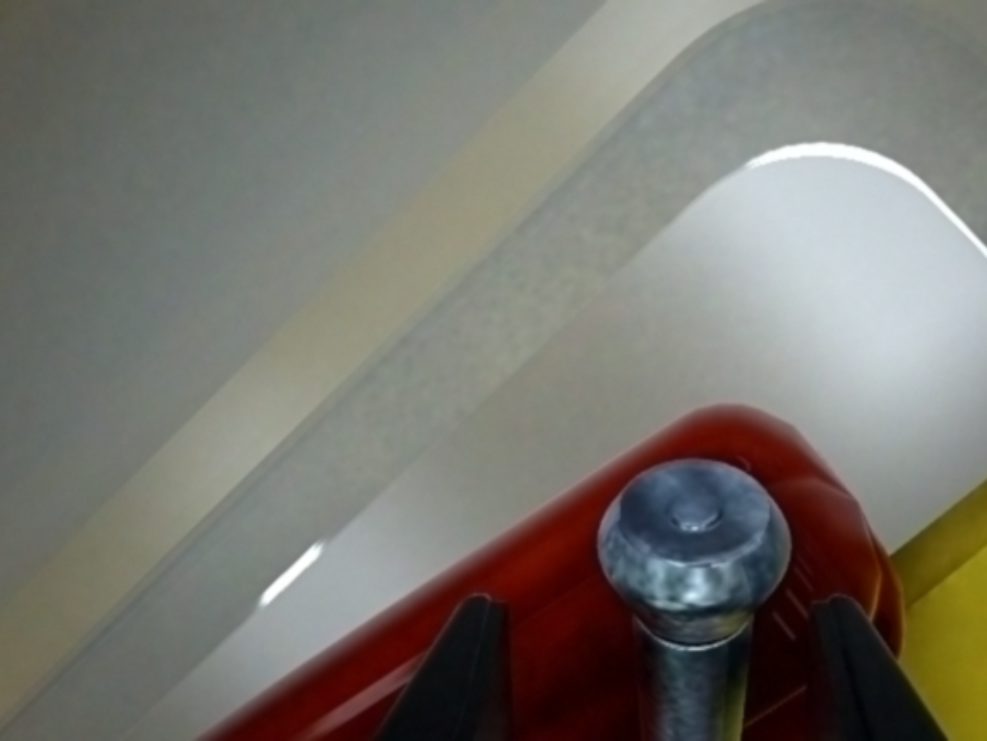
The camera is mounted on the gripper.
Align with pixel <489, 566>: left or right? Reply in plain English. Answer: In the photo, pixel <489, 566> is found to the left of the gripper.
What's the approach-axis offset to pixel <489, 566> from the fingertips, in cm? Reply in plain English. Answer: The along-axis distance from the fingertips to pixel <489, 566> works out to 1.4 cm.
